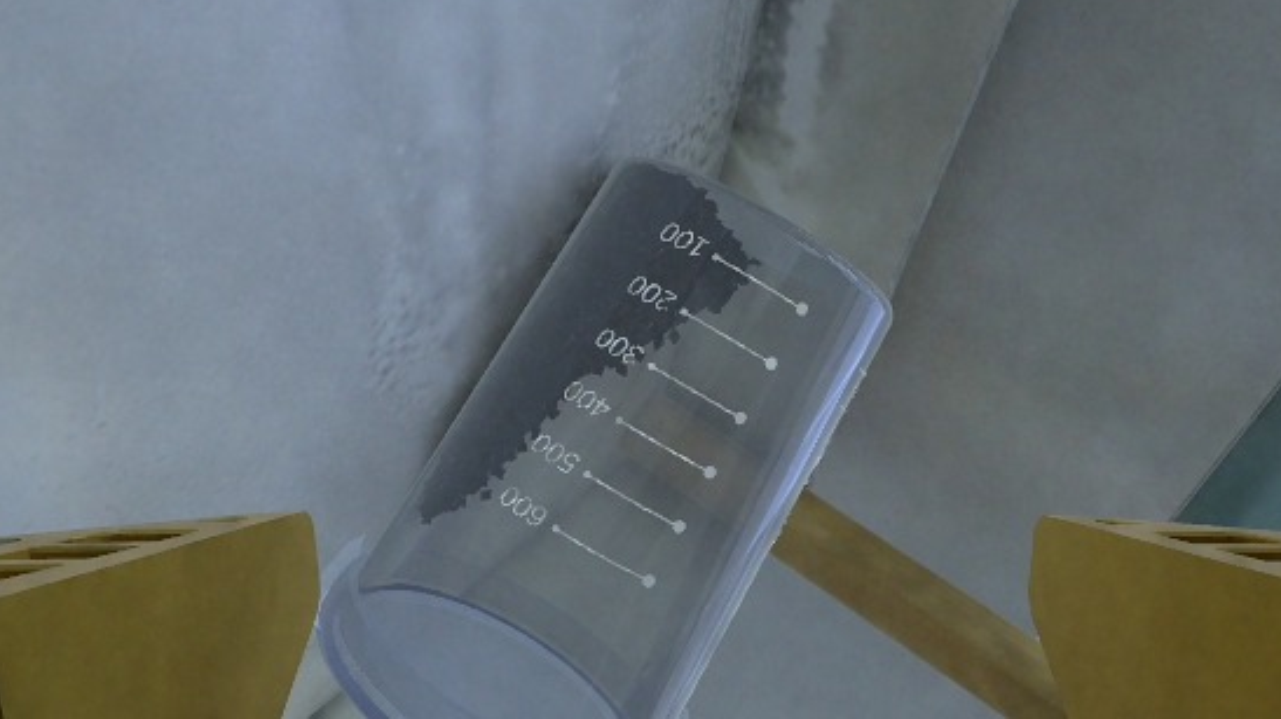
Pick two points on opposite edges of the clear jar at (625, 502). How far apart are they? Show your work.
Real size ≈ 8.2 cm
Opposite edges: (473, 392), (747, 590)
Size in pixels = √((747 - 473)² + (590 - 392)²) = 338 px
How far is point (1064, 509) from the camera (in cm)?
34.9
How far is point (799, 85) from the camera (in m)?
0.28
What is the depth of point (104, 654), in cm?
7.6
